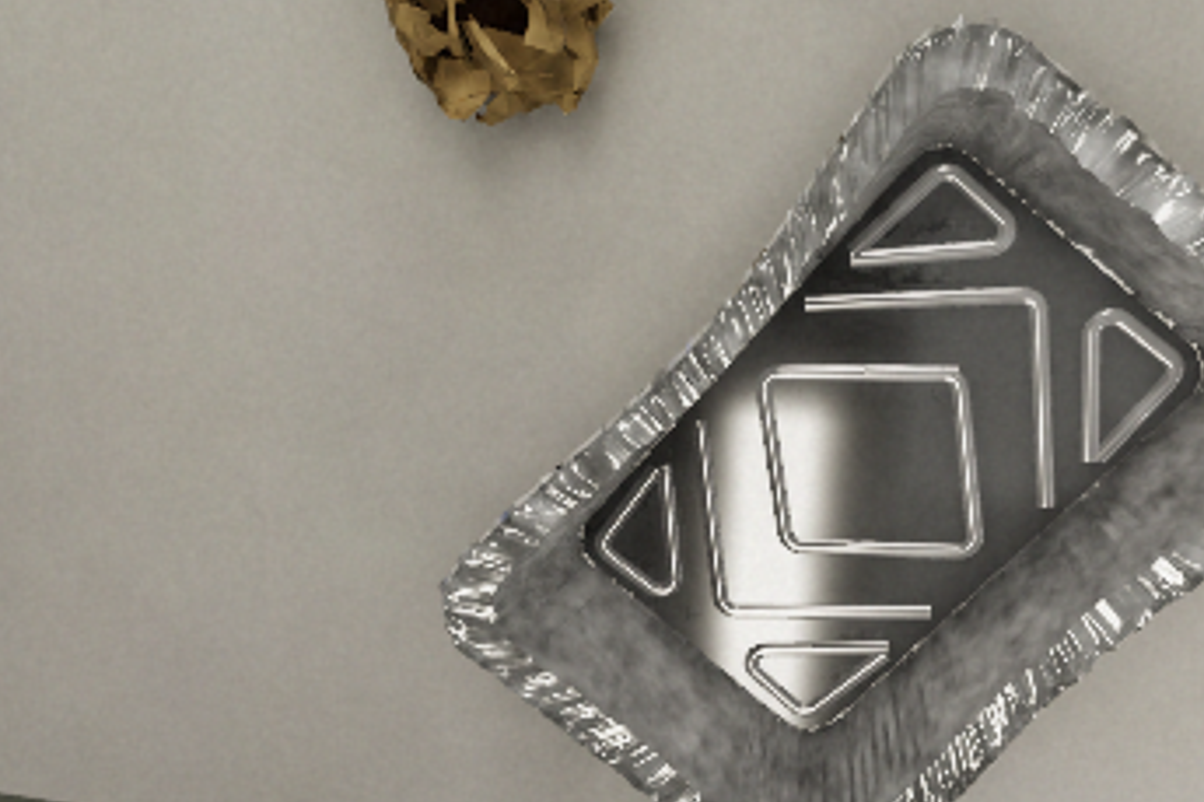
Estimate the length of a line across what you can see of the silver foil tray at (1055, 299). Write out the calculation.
Physical span ≈ 13.9 cm
Edge pixels: (716, 315), (1105, 654)
Span in pixels = √((1105 − 716)² + (654 − 315)²) = 516 px
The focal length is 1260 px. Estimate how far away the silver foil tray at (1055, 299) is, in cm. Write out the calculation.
Depth = focal length × physical span ÷ span in pixels = 1260 × 13.9 ÷ 516 = 33.9 cm
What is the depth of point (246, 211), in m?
0.395
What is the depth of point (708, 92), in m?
0.356
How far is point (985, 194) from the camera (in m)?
0.349
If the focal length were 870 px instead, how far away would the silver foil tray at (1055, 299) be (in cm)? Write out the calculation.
Depth = focal length × physical span ÷ span in pixels = 870 × 13.9 ÷ 516 = 23.4 cm
